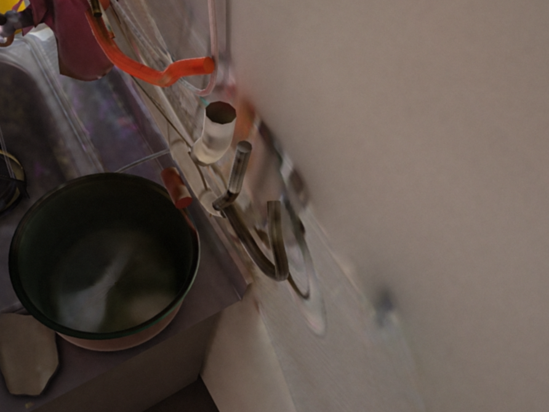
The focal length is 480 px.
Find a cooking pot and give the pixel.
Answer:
[106, 268]

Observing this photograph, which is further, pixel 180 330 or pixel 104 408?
pixel 104 408

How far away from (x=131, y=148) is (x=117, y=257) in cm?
21.7

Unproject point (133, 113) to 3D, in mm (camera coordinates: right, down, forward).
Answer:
(-257, -170, 870)

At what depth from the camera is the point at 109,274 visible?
724 millimetres

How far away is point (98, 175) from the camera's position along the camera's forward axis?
2.172 ft

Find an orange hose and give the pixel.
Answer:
(175,71)

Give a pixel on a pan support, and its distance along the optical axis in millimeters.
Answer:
[23, 192], 959 millimeters

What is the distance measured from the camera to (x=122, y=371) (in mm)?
869

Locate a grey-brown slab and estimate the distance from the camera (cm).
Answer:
(18,333), 64.9 cm

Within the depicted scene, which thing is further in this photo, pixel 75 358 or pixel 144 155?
pixel 144 155

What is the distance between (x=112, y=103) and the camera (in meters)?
0.90

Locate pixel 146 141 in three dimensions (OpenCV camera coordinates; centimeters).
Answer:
(-23.2, -11.6, 86.6)

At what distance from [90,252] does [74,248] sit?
25 mm

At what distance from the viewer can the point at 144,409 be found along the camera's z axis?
52.50 inches

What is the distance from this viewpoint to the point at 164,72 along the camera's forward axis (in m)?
0.52

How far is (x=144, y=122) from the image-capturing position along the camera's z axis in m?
0.83

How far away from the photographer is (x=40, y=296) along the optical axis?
2.195 ft

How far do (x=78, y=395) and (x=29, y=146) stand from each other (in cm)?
54.5

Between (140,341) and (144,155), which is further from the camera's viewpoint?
(144,155)

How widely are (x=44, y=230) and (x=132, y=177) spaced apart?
0.468 ft
